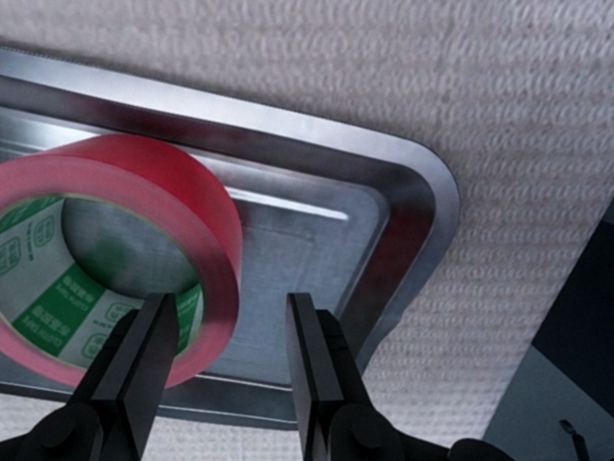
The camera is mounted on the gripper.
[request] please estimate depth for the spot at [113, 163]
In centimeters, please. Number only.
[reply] 7.0
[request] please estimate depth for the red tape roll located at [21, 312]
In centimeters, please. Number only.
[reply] 9.1
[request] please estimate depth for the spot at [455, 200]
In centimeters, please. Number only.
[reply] 13.3
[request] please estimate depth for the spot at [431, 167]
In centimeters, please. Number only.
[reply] 12.5
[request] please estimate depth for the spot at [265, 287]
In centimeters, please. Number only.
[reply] 15.3
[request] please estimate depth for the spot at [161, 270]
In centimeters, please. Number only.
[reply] 13.7
